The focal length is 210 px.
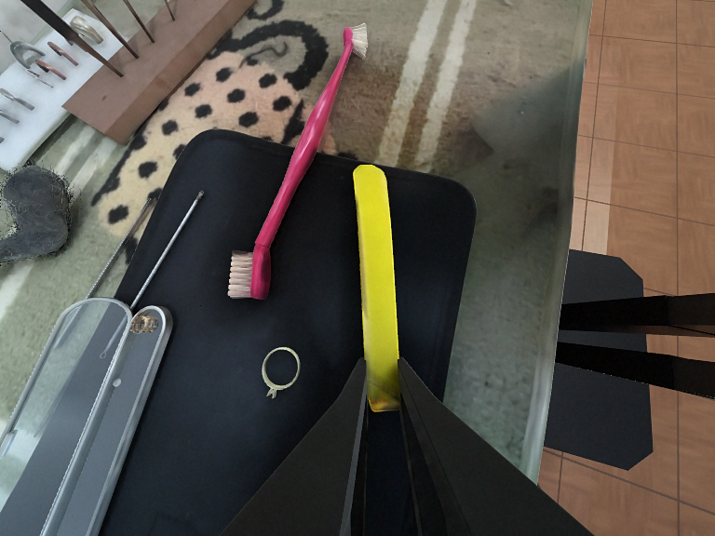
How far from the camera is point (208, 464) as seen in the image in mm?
117

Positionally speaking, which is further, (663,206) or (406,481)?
(663,206)

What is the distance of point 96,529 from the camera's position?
106mm

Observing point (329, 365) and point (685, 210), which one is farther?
point (685, 210)

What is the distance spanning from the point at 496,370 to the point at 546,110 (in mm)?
190

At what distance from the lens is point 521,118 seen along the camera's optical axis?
160 mm

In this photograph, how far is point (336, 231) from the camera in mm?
143

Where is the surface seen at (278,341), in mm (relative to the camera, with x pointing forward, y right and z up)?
(130, -48, -45)

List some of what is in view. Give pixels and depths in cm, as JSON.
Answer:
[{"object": "silver ring", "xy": [16, 52], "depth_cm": 18.9}, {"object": "yellow nail file", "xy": [379, 380], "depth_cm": 9.6}, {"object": "pink brush", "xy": [249, 273], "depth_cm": 12.9}]

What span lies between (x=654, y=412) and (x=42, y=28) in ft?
5.697

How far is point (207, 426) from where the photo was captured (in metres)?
0.122

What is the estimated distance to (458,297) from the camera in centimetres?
12.7

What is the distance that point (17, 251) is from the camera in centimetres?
14.7

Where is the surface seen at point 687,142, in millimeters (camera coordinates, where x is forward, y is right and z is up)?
(1040, 1605, 609)

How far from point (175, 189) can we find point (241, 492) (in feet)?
0.642

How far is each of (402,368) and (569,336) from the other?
0.866m

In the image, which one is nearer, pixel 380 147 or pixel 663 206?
pixel 380 147

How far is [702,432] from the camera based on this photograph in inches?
30.42
